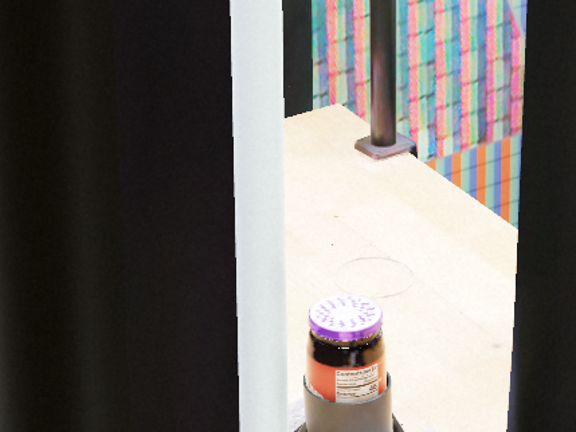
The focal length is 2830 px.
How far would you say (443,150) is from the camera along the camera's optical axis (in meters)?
3.598

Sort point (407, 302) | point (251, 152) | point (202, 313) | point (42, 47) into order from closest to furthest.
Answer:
point (42, 47)
point (251, 152)
point (202, 313)
point (407, 302)

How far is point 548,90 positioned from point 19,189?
0.286 meters

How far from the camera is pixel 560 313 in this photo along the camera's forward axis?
159.4 cm

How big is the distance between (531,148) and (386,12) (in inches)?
57.50

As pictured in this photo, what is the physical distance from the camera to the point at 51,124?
1.489 m

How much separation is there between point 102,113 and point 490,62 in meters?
2.083

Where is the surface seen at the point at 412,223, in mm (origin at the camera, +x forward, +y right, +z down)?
(2911, 129, 8)

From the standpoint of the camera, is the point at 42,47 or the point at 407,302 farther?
the point at 407,302

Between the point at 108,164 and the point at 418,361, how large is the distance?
1.156 meters

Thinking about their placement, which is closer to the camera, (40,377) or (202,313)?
(40,377)

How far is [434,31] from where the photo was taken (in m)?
3.514

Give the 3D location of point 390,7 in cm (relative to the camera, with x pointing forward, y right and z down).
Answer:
(296.4, 10.7, -21.9)

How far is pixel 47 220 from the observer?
1.510 metres

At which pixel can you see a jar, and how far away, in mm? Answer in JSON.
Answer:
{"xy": [367, 369], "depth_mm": 2484}

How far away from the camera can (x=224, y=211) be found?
1.738 metres

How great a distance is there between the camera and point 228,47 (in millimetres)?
1687

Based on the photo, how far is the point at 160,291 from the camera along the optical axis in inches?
70.08
